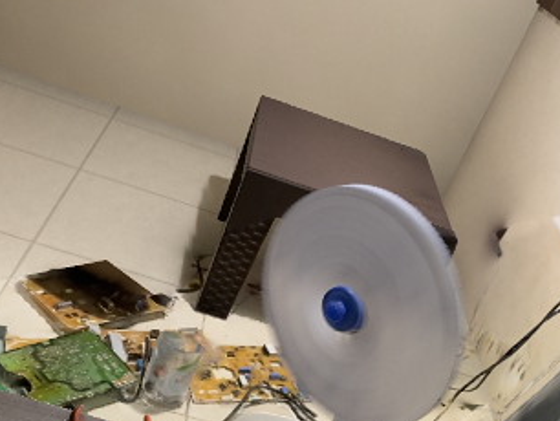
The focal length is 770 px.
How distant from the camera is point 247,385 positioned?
170.9 cm

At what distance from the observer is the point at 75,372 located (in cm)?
153.1

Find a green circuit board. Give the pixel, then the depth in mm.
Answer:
(96,365), 1566 mm

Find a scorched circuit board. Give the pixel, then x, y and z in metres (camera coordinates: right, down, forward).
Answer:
(75, 293), at (-0.473, 0.194, 1.776)

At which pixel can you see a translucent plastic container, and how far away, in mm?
[169,356], 1558 mm

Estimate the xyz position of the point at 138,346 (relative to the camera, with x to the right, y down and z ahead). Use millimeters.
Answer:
(-319, 308, 1716)

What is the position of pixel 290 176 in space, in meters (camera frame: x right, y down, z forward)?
(0.023, -0.077, 1.798)

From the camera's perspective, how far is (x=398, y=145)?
7.488 ft

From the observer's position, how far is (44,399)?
143.8 centimetres

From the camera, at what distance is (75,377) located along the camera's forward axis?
59.72 inches

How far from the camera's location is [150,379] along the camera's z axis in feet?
5.174

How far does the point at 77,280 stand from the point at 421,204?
86.6 centimetres

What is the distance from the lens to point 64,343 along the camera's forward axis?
1.601 metres

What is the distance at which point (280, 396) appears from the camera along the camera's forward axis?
1735 mm
